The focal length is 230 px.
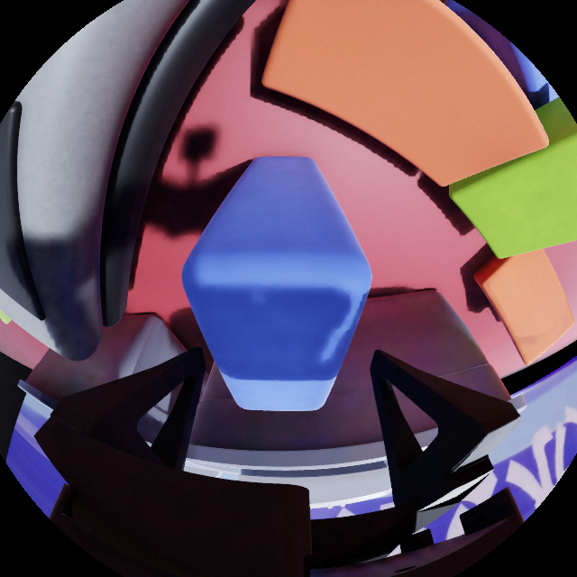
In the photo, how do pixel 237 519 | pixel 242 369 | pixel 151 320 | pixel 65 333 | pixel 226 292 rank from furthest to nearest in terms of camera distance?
pixel 151 320, pixel 65 333, pixel 242 369, pixel 226 292, pixel 237 519

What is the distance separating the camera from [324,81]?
130 millimetres

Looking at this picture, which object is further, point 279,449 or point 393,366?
point 279,449

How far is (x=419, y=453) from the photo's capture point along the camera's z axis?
71 millimetres

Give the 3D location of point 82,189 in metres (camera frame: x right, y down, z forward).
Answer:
(-0.132, -0.063, 0.095)

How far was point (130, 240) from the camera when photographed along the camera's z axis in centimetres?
21.6

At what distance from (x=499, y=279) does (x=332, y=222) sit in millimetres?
392

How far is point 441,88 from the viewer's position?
9.4 centimetres

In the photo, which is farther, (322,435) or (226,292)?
(322,435)

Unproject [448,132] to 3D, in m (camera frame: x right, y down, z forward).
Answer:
(0.139, -0.135, 0.131)

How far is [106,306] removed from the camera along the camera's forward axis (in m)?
0.251

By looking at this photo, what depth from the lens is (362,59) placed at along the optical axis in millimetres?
98

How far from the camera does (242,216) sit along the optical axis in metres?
0.101

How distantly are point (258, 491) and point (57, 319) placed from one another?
250mm

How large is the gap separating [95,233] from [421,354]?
393 millimetres

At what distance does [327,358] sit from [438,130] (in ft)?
0.676

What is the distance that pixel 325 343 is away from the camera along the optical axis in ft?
0.323
